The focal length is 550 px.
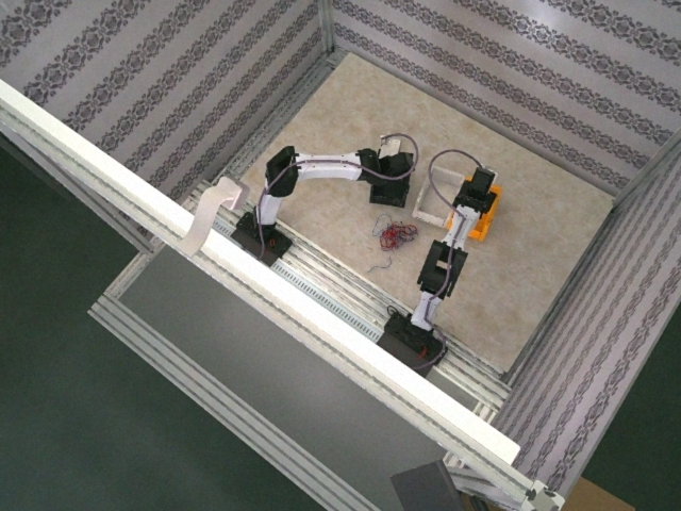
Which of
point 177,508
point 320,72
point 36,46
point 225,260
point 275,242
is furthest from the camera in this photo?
point 177,508

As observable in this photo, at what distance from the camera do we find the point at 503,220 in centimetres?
181.2

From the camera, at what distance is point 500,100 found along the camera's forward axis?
5.925 ft

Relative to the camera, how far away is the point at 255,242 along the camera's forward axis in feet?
6.022

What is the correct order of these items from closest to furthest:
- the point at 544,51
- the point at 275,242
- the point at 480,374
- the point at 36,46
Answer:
the point at 36,46 → the point at 544,51 → the point at 480,374 → the point at 275,242

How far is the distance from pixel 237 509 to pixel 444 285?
60.46 inches

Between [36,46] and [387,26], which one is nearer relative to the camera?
[36,46]

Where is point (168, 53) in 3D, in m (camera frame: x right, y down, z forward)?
(-0.459, -0.538, 1.457)

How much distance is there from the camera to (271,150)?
1.963m

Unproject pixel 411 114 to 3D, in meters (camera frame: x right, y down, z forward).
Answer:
(0.256, -0.510, 1.977)

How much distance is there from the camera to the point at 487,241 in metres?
1.791

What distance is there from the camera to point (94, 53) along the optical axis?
1259 millimetres

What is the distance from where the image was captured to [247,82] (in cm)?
183.7

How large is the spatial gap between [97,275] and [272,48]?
1509 mm

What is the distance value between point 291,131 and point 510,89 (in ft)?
2.510

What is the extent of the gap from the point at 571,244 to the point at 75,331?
2211mm

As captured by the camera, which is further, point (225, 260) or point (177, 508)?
point (177, 508)

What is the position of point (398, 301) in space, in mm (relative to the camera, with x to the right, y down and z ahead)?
(187, 149, 1760)

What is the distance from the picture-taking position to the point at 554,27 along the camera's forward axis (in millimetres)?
1441

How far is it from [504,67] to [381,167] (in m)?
0.526

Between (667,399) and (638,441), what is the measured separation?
0.733ft

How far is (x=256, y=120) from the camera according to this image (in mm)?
2024

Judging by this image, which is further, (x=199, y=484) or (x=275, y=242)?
(x=199, y=484)
